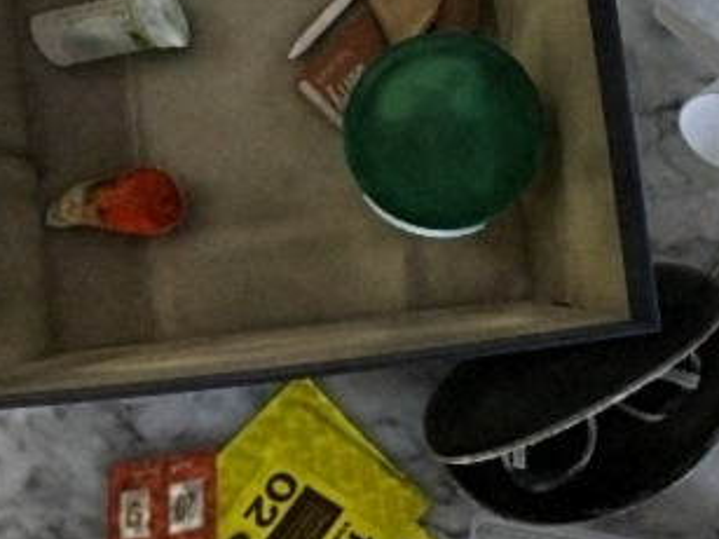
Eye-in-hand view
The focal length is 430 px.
Of the pair the small green plastic tub at (450,127) and the small red packet at (148,526), the one farther out is the small red packet.
Measured from the camera, the surface at (385,519) is 0.258 m away.
Going straight from the small green plastic tub at (450,127) to the small red packet at (148,526) covers 0.289 m.
distance from the surface at (453,22) to the surface at (553,397) is roughly 0.208 m
Behind the surface at (553,397), at a greater camera distance, sits the surface at (324,315), by 0.088 m.
The real-world distance between the surface at (125,258) and the surface at (300,45) is approximately 0.171 m.
